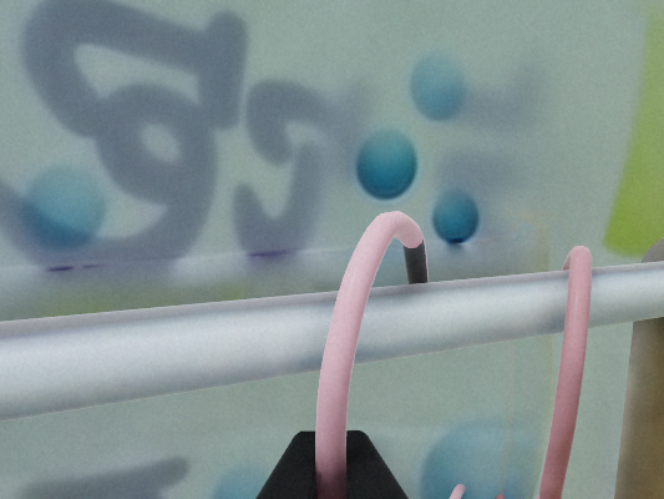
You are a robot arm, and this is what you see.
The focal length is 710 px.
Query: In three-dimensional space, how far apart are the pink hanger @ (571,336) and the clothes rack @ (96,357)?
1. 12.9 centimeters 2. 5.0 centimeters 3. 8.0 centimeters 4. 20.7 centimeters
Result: 3
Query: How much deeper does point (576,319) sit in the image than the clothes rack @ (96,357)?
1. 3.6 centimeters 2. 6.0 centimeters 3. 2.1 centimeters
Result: 1
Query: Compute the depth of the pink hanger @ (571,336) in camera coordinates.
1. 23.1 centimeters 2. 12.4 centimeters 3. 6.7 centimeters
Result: 2
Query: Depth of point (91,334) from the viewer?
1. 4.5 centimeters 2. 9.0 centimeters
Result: 2
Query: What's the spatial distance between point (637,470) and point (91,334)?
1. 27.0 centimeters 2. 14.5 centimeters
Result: 2
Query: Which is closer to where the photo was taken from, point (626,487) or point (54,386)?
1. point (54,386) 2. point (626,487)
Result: 1
